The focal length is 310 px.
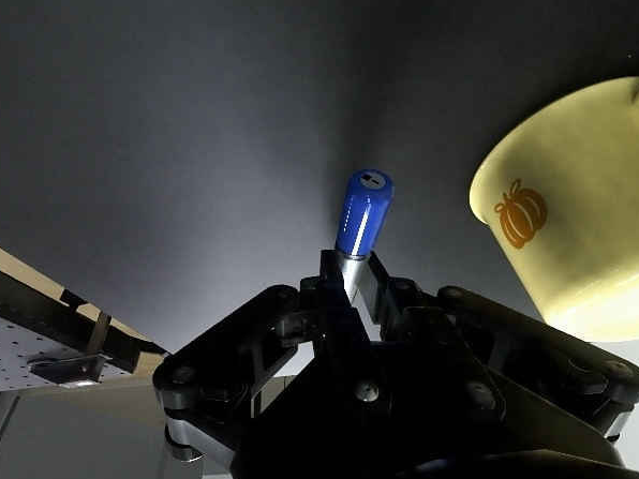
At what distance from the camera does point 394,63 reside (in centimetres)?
13.5

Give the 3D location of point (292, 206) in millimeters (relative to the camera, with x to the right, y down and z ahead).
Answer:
(-18, -20, 192)

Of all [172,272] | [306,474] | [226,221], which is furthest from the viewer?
[172,272]

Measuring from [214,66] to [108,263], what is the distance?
0.168 metres

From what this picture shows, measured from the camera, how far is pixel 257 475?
57mm

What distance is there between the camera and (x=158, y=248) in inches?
8.32

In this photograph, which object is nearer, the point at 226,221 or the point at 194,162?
the point at 194,162

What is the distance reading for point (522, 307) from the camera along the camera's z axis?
0.323m

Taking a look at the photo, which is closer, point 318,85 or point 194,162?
point 318,85

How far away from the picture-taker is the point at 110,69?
12.5 centimetres

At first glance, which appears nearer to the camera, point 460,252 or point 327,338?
point 327,338

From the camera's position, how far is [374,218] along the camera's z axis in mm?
125

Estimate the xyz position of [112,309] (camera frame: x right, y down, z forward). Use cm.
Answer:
(-18.9, 6.4, 27.0)

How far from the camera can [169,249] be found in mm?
213

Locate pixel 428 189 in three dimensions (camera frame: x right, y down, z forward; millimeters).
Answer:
(63, -29, 190)

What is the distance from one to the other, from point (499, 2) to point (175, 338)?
1.175 ft

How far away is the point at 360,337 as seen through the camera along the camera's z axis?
0.288 feet

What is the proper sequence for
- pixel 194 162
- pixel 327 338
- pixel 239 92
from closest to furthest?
pixel 327 338 → pixel 239 92 → pixel 194 162

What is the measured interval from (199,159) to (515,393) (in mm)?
159

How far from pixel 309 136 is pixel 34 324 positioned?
0.325m

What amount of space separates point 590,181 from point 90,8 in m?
0.196

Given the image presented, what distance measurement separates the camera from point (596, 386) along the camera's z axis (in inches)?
3.29

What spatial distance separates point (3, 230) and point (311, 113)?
206 millimetres
